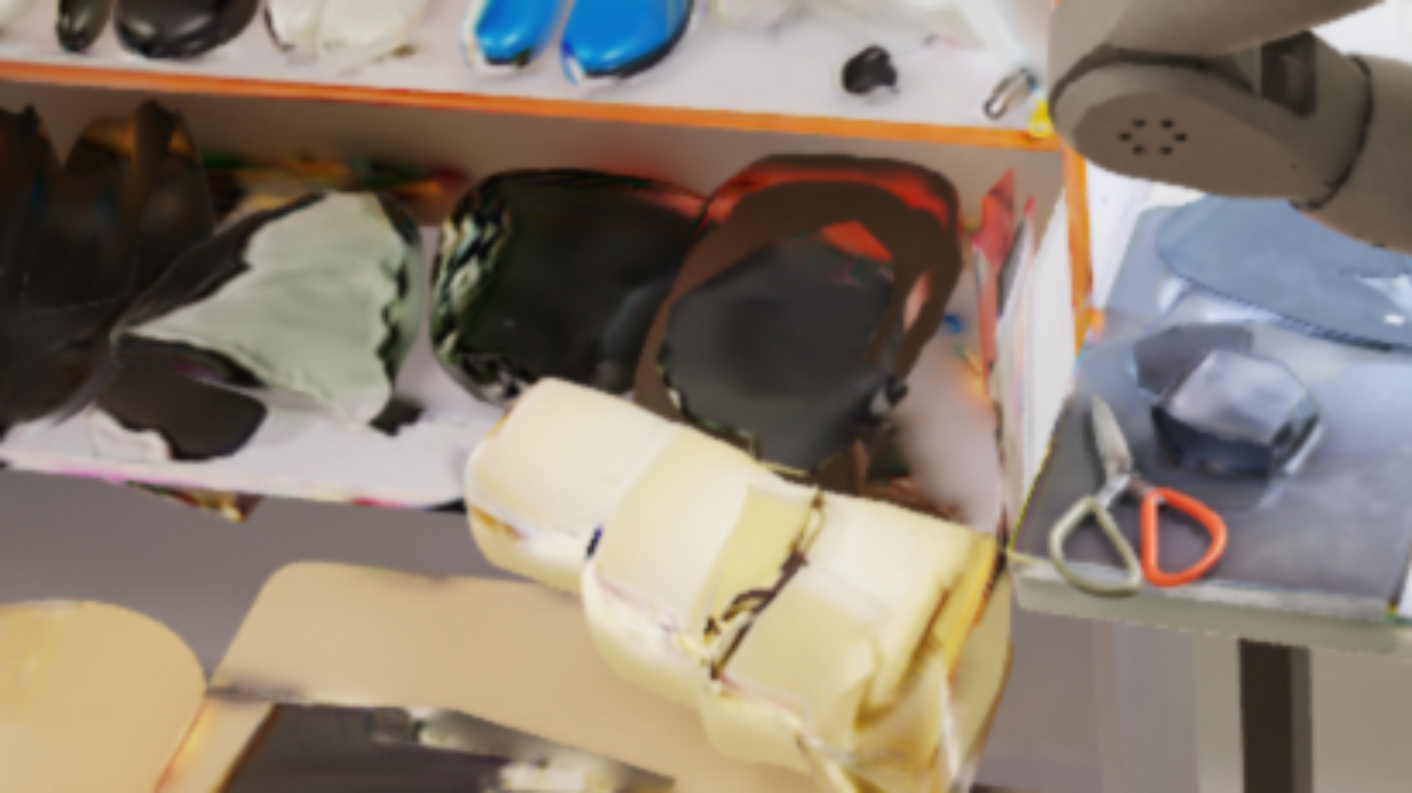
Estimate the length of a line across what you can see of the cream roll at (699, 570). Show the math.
Physical size ≈ 41.0 cm
Edge pixels: (470, 455), (985, 713)
Size in pixels = √((985 − 470)² + (713 − 455)²) = 576 px
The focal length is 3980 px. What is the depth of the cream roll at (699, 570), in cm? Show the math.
Depth = focal length × physical size ÷ size in pixels = 3980 × 41.0 ÷ 576 = 283.3 cm
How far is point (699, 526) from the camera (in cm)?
275.5
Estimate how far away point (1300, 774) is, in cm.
312.7
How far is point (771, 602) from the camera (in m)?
2.75
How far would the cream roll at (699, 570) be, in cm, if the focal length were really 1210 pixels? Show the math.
Depth = focal length × physical size ÷ size in pixels = 1210 × 41.0 ÷ 576 = 86.1 cm
